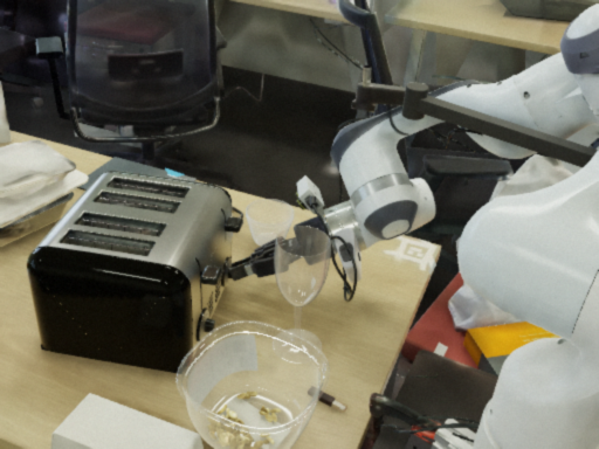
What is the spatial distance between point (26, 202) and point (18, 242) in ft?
0.285

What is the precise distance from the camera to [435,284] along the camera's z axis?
249.0 centimetres

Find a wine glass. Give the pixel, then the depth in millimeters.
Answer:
(297,264), 960 millimeters

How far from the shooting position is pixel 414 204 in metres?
1.038

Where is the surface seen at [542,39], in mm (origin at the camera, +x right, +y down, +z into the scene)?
(901, -688, 2538)

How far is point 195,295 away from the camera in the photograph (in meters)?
0.995

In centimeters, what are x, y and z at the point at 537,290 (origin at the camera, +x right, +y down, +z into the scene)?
(20.6, 5.7, 59.1)

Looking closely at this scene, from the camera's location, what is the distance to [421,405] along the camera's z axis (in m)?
1.023

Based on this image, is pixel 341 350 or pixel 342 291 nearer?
pixel 341 350

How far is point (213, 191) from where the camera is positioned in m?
1.126

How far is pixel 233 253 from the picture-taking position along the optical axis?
4.266ft

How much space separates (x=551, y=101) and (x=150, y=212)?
59.8 cm

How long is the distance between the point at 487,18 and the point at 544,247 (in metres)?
2.348

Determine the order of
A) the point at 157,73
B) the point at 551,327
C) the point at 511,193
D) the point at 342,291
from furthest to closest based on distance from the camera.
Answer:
the point at 157,73 → the point at 511,193 → the point at 342,291 → the point at 551,327

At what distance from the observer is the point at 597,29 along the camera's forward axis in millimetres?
751

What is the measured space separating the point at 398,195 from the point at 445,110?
159mm

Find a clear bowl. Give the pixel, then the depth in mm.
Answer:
(279,363), 992 mm

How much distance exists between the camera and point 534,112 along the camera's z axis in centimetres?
89.1

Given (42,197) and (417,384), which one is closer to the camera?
(417,384)
